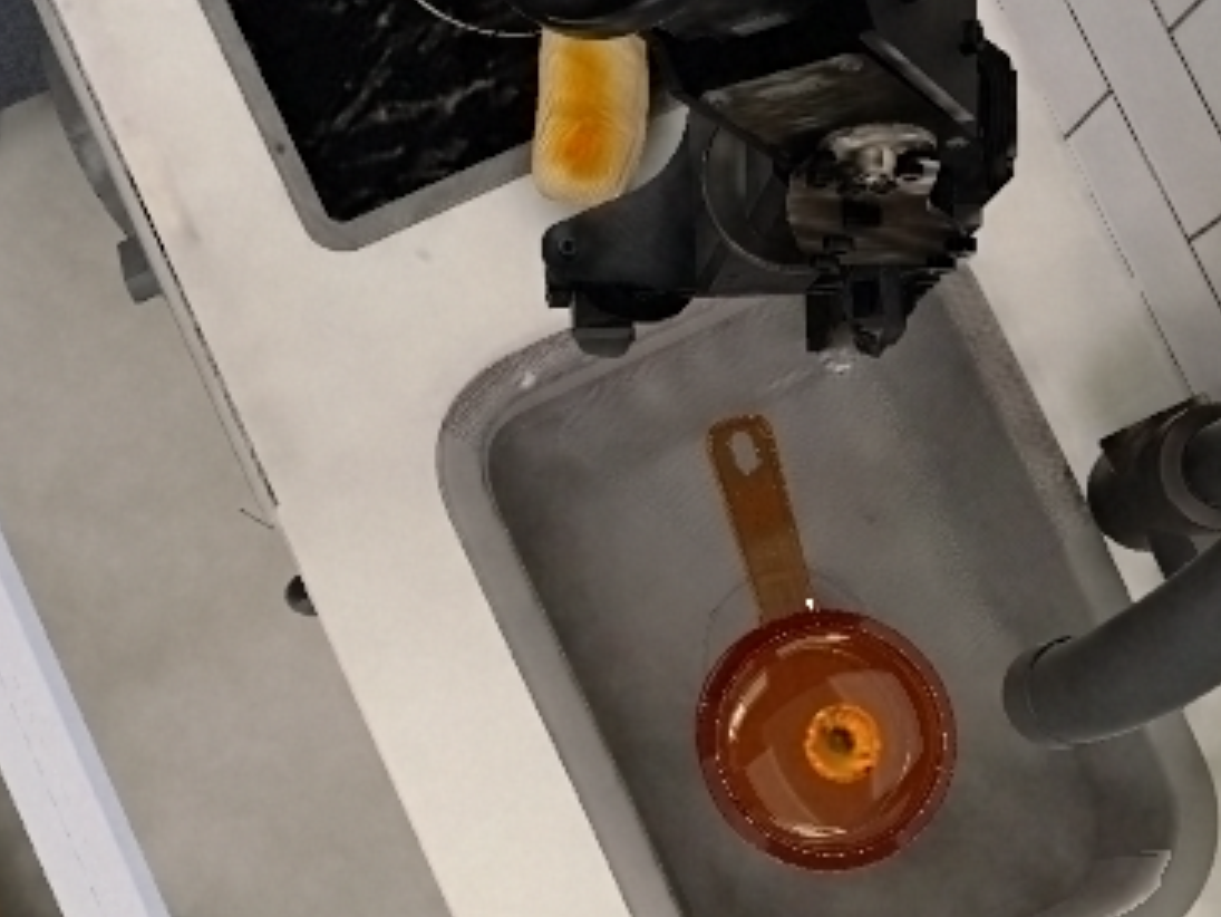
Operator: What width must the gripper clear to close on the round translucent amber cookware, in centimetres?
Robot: around 8.5 cm
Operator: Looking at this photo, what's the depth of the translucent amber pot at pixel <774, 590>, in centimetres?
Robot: around 49.9 cm
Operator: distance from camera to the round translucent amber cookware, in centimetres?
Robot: around 47.5 cm
